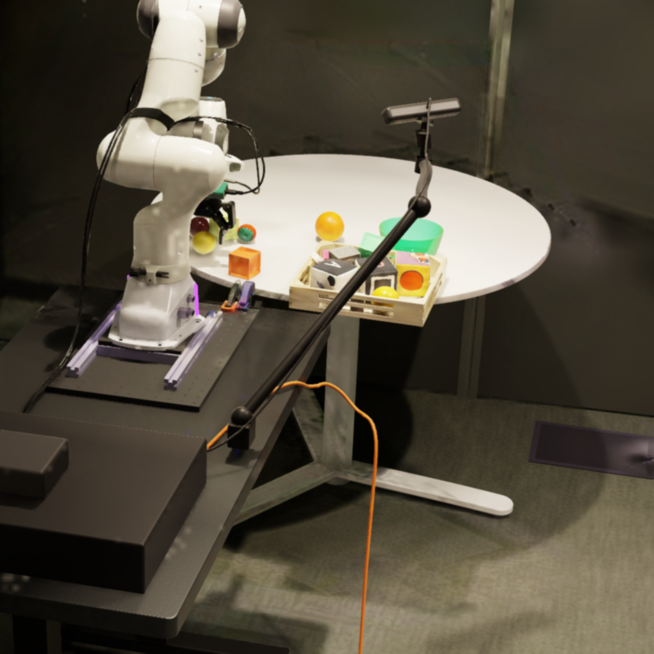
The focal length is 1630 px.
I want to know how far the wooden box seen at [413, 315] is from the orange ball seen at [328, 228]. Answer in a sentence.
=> Measured in 3D, the distance from the wooden box seen at [413, 315] to the orange ball seen at [328, 228] is 0.48 m.
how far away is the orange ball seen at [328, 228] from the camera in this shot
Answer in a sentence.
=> The range from the camera to the orange ball seen at [328, 228] is 3.89 m.
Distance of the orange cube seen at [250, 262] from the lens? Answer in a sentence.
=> From the lens, the orange cube seen at [250, 262] is about 3.69 m away.
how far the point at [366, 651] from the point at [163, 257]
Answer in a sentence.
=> The real-world distance between the point at [366, 651] and the point at [163, 257] is approximately 1.07 m.
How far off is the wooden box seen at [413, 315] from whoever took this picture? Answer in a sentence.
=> The camera sees the wooden box seen at [413, 315] at a depth of 3.50 m.
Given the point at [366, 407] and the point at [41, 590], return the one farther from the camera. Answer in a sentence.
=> Of the point at [366, 407] and the point at [41, 590], the camera is farther from the point at [366, 407].
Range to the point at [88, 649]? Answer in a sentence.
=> The point at [88, 649] appears at a camera distance of 3.62 m.
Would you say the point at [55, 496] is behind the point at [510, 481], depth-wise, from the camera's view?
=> No
